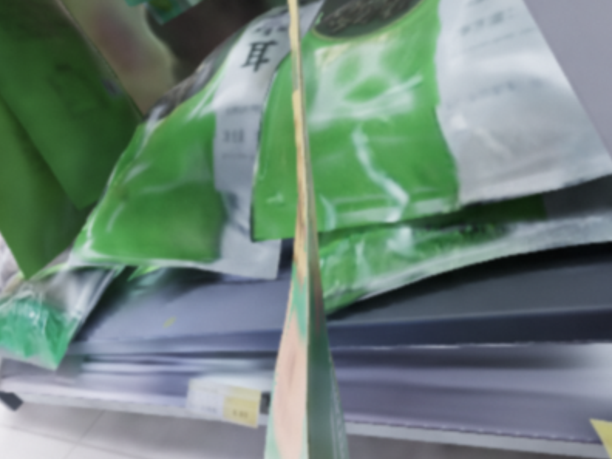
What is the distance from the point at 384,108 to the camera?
0.34m

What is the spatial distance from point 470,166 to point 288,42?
0.21 meters

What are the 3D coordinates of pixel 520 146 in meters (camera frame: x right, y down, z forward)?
(0.085, -0.033, 0.288)

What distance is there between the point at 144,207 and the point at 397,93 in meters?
0.25

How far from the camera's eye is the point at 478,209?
0.32 metres

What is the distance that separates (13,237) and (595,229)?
474 mm

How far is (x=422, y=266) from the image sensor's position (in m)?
0.34

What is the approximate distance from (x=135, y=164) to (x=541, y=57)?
332mm

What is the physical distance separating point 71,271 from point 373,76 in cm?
39.4

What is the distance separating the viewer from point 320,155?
38.2cm

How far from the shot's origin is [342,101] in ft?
1.23

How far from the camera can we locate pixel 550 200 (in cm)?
29.6

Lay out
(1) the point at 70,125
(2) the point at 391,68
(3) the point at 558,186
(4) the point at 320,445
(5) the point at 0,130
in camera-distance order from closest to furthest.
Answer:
1. (4) the point at 320,445
2. (3) the point at 558,186
3. (2) the point at 391,68
4. (5) the point at 0,130
5. (1) the point at 70,125

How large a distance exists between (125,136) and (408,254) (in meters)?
0.46

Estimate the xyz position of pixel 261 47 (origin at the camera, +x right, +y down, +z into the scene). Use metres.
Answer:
(-0.028, -0.118, 0.479)

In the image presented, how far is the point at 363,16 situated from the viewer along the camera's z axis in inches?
15.74

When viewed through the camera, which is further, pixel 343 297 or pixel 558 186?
pixel 343 297

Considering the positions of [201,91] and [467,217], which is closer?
[467,217]

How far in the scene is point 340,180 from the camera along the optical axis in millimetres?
376

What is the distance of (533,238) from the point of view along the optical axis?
299 mm

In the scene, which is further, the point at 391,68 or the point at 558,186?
the point at 391,68

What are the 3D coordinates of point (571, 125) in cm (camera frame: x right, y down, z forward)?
(9.8, -3.8, 26.8)

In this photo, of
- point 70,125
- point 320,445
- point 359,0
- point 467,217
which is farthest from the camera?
point 70,125
